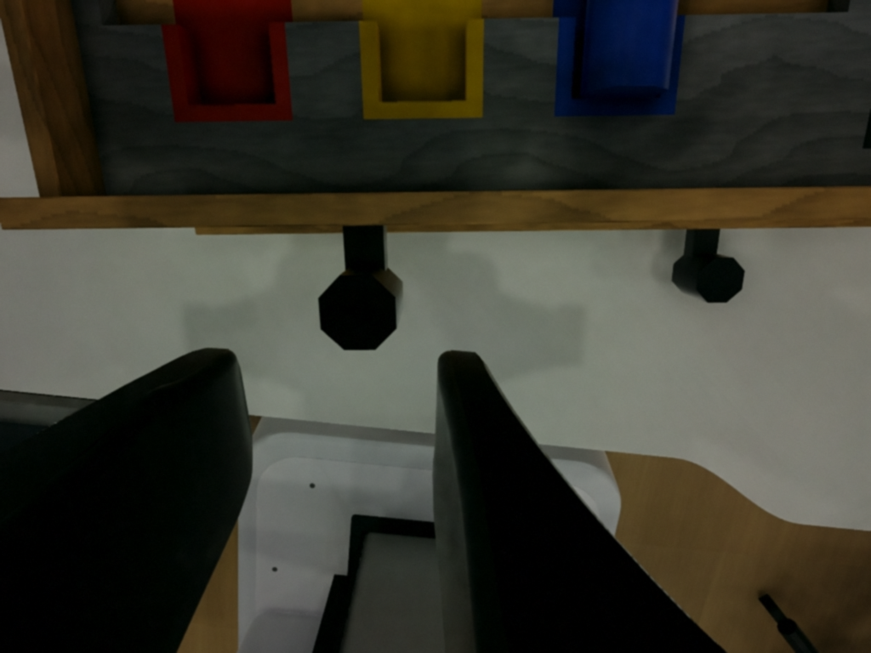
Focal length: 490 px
The spot at x=246, y=355: how far in front of the fingers, along the direction the hand points? (in inches) Tell me briefly.
Answer:
The spot at x=246, y=355: 4.1 in.
can u tell if the spot at x=869, y=57 is left or right of gripper
Tell me briefly.
Answer:
The spot at x=869, y=57? right.
Tell me if the spot at x=601, y=380 is further right than the fingers. Write 1 for yes and 0 for no.
Answer:
1
Based on the wrist camera, what up or down move of the end effector aligns it with the spot at x=869, y=57? (in inches) Tell me briefly.
Answer:
1.8 in up in the wrist view.
How far is the spot at x=601, y=380 from where the picture was taken? (in inches) Tell me briefly.
Answer:
It's roughly 7.6 in from the lens.
How far ahead of your fingertips is the spot at x=869, y=57, counting only the way the gripper faces? (in inches) Tell me briefly.
Answer:
1.6 in from the fingertips.
Give me the side offset to the spot at x=246, y=355, measured from the fingertips. (in inches) Tell me briefly.
Answer:
Best guess: 2.4 in left.
